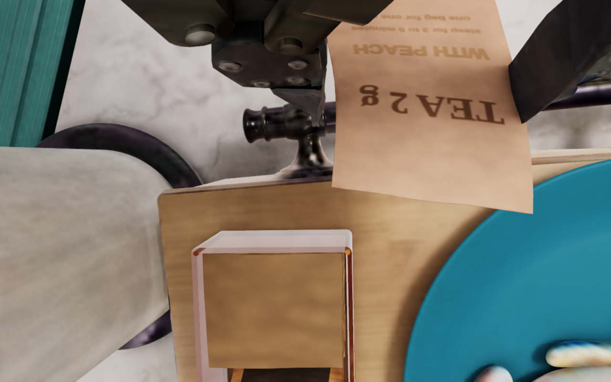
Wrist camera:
Estimate the distance from the camera to the point at <430, 223>.
=> I'd say 30 centimetres.
Could you figure out which of the point at <2, 22> and the point at <569, 277> is farther away?
=> The point at <2, 22>, I'd say.
camera to the point at <337, 354> distance pls
=> It's about 26 centimetres away.
